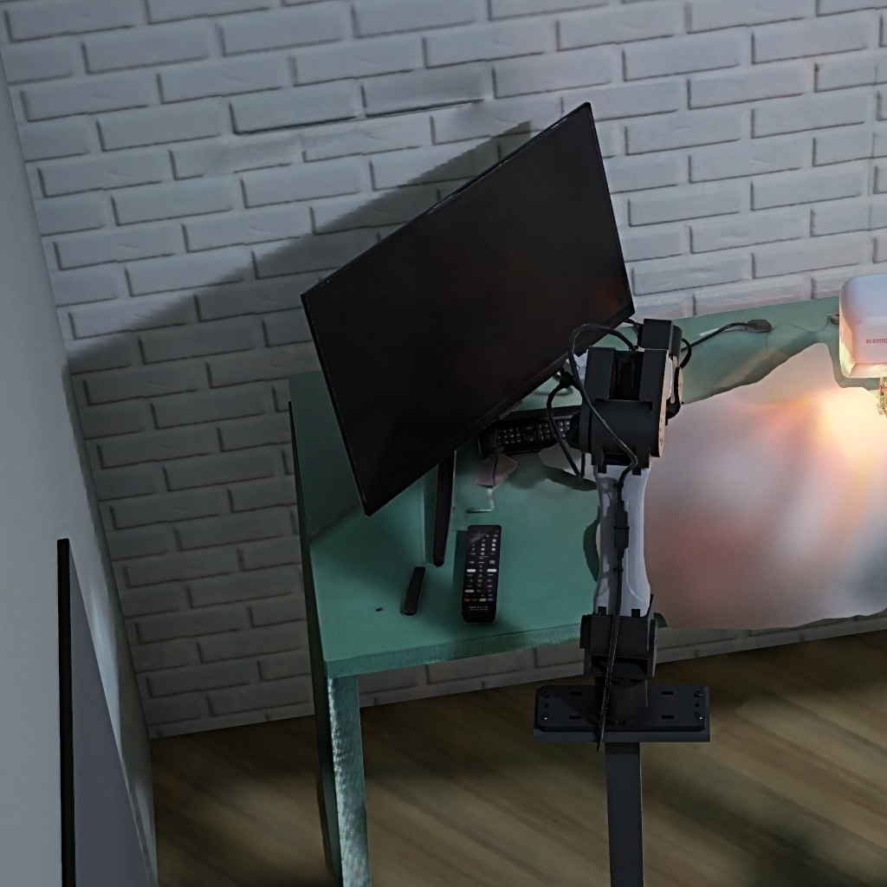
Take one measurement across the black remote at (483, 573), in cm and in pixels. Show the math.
Physical size ~ 4.6 cm
Endpoints: (463, 572), (498, 575)
Size in pixels = sqrt((498 - 463)**2 + (575 - 572)**2) = 35 px
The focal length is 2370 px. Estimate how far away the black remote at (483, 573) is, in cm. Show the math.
Distance = focal length * physical size / size in pixels = 2370 * 4.6 / 35 = 311.5 cm
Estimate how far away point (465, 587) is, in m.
3.041
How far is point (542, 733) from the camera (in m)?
2.837
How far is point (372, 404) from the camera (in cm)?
298.9
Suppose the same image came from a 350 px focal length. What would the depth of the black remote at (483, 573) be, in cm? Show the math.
Distance = focal length * physical size / size in pixels = 350 * 4.6 / 35 = 46.0 cm
